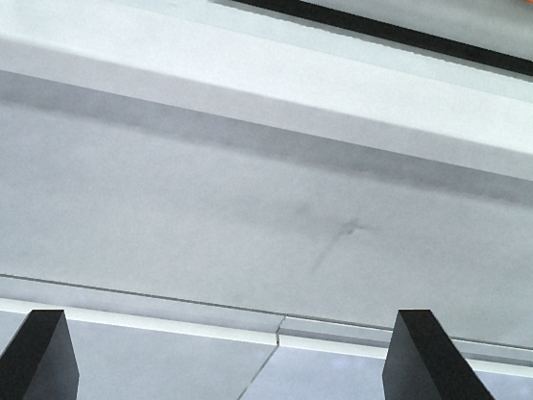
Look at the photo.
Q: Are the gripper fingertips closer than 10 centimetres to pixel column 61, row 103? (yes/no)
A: no
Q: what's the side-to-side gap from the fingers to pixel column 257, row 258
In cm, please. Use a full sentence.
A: The left/right displacement of pixel column 257, row 258 relative to the tool tip is 2.2 centimetres to the right.
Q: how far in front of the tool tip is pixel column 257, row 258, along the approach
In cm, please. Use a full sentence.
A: Pixel column 257, row 258 lies ahead of the gripper tips, along the gripper axis, by 25.0 centimetres.
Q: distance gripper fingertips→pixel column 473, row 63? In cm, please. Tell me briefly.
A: Distance from the fingertips to pixel column 473, row 63: 31.2 centimetres.
